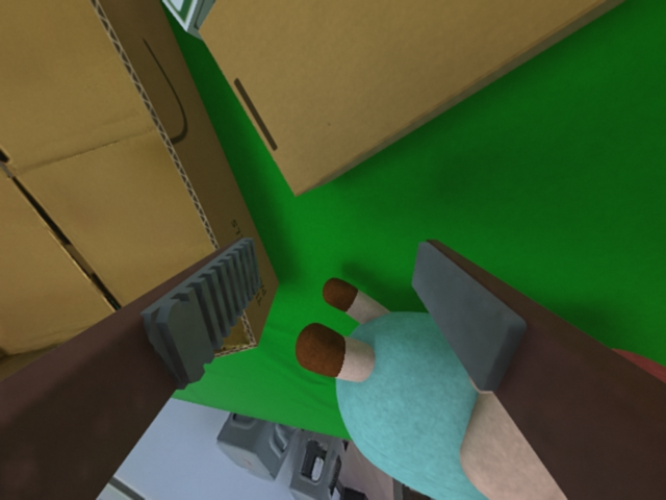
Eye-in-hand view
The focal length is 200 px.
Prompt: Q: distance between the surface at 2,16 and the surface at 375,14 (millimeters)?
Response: Around 252 mm, point to point.

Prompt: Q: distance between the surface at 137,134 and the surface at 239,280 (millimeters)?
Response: Around 189 mm, point to point.

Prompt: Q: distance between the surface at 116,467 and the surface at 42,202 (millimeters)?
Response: Around 271 mm, point to point.

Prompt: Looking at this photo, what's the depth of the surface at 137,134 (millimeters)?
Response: 158 mm, roughly.

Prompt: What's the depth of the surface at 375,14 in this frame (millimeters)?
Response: 65 mm from the camera.

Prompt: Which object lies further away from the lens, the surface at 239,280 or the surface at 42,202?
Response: The surface at 42,202, I'd say.

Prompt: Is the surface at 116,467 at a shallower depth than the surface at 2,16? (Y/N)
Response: Y

